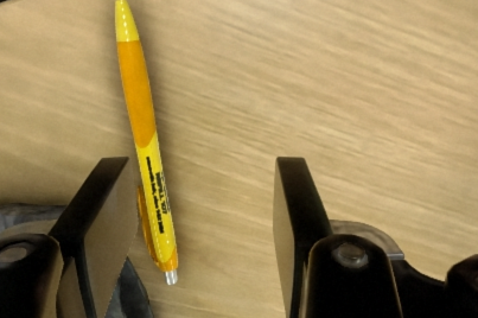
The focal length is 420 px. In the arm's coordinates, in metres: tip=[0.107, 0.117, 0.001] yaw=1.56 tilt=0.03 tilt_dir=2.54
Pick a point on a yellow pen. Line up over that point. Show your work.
Yellow pen: at (131, 52)
Spot straight below the gripper: (213, 104)
Offset right in the image ≈ -0.032 m
Offset up in the image ≈ 0.025 m
Image right, in the arm's axes = (cos(yaw), sin(yaw)) = (cos(1.56), sin(1.56)) = (0.011, 1.000)
Image up, in the arm's axes = (-sin(yaw), cos(yaw)) = (-1.000, 0.011)
Move = offset right · image right + offset up · image up = -0.032 · (0.011, 1.000) + 0.025 · (-1.000, 0.011) = (-0.025, -0.032) m
Goal = tip + move = (0.107, 0.117) + (-0.025, -0.032) = (0.082, 0.085) m
Distance to move = √((-0.025)² + (-0.032)²) = 0.041 m
Lined up before moving (within 0.02 m)? 0.041 ≥ 0.02, so no
